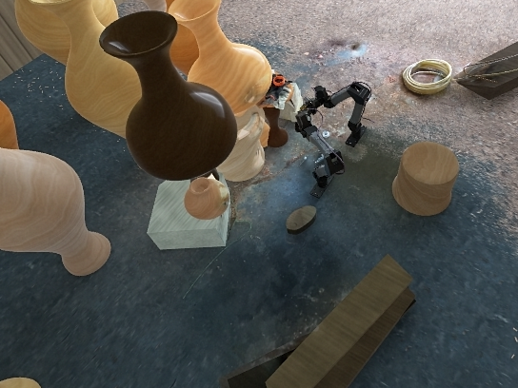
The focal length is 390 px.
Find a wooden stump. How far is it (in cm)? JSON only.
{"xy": [415, 177], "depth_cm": 208.8}
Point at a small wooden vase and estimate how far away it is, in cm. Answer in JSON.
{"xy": [213, 193], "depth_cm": 202.5}
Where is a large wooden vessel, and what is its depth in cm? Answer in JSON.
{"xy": [239, 76], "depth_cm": 208.5}
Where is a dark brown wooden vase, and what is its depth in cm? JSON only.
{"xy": [186, 141], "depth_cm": 170.7}
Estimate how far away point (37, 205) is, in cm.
162.6
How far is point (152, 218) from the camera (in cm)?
213.1
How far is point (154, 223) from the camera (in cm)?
211.1
